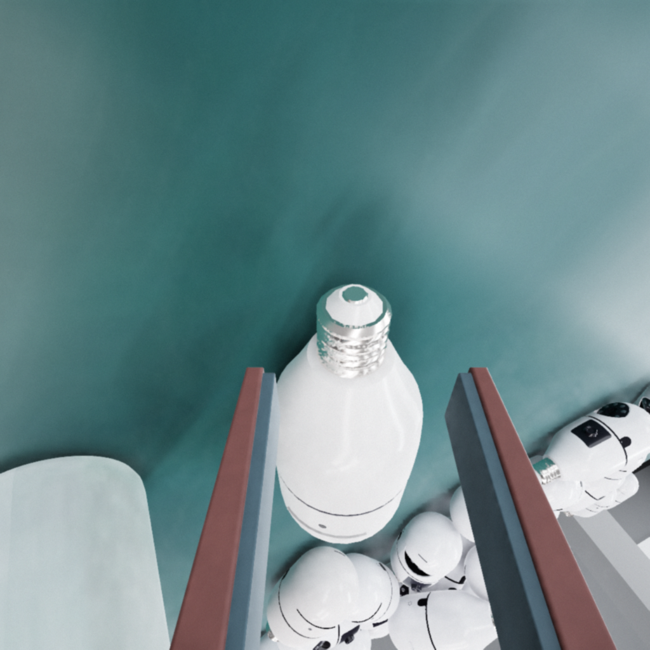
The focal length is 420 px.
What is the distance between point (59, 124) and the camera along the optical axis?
96 millimetres

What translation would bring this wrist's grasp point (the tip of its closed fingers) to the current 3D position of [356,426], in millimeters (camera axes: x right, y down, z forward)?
(0, 18, 31)

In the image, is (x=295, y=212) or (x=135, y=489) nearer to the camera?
(x=295, y=212)

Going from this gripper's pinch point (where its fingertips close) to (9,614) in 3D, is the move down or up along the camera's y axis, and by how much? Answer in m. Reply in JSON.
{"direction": "down", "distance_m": 0.071}

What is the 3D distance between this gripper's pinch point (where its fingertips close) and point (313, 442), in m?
0.046

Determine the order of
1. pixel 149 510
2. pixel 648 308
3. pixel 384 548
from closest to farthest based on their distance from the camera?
1. pixel 149 510
2. pixel 648 308
3. pixel 384 548

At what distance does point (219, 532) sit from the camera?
0.255 feet

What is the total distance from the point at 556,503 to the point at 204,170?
55.6 centimetres

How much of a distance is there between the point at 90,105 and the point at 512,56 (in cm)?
12.3

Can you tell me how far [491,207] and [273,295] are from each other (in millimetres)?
99

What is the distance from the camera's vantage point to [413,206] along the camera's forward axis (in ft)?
0.523

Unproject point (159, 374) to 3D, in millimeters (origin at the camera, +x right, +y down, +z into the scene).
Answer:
(-64, 19, 165)

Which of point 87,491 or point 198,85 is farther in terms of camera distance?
point 87,491

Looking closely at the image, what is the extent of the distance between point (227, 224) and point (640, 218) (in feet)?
0.769

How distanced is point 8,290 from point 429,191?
0.456ft

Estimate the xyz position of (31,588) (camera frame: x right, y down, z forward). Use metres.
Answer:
(-0.094, 0.084, 0.135)

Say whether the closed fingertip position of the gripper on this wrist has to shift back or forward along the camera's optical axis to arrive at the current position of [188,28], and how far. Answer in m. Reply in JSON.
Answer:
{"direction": "back", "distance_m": 0.021}

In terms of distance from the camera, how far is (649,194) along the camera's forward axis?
0.224 meters

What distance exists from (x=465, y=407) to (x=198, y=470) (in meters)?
0.171

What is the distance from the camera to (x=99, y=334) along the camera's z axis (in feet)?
0.460

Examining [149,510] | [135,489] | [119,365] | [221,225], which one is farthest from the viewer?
[149,510]

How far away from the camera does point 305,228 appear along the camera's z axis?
0.145 meters

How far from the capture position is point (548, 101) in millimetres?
151

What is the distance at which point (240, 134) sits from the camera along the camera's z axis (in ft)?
0.376

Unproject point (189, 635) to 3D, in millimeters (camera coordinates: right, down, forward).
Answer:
(-21, 49, 67)

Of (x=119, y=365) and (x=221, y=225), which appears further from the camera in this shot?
(x=119, y=365)

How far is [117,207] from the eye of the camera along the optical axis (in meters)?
0.114
